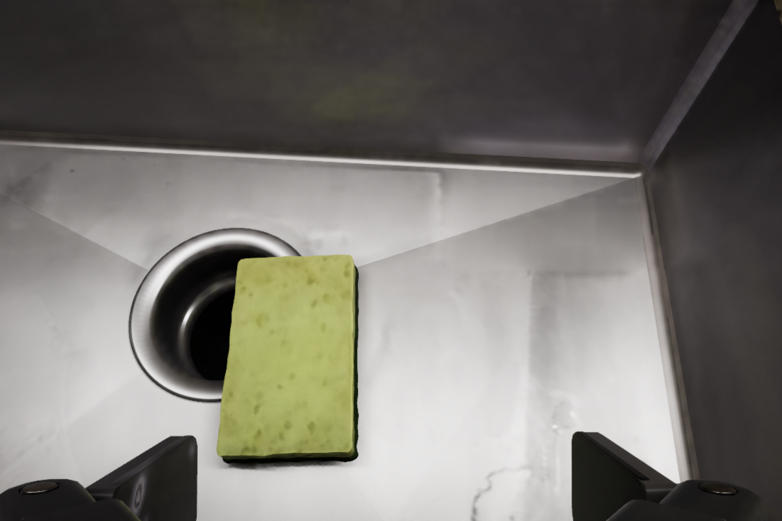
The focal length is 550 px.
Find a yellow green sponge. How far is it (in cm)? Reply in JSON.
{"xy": [315, 348], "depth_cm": 30.2}
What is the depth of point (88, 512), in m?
0.06
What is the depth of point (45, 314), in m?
0.33
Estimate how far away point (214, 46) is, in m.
0.30
